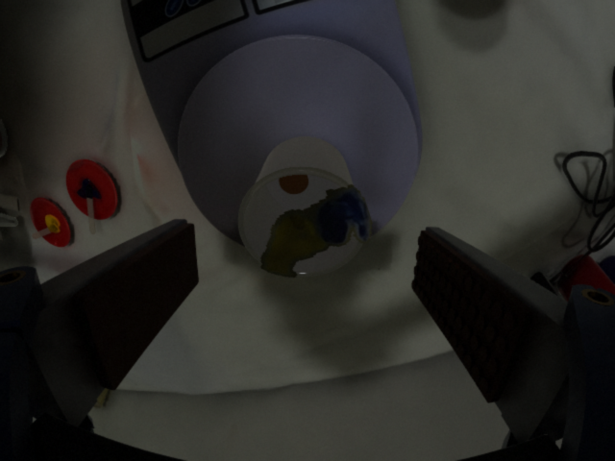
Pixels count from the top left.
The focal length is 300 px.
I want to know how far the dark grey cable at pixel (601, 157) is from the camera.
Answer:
16.2 centimetres
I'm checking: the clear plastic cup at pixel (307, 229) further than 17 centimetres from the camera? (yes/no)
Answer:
no
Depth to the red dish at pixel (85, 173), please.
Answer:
21.2 centimetres
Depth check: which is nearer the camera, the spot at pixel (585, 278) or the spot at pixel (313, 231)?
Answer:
the spot at pixel (313, 231)
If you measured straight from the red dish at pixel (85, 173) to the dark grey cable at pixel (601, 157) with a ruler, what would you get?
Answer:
43.7 centimetres
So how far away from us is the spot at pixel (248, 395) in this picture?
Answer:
40.3 centimetres
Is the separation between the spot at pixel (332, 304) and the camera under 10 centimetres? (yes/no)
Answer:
no
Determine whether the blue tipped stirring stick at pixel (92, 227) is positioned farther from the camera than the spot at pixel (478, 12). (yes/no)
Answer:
yes
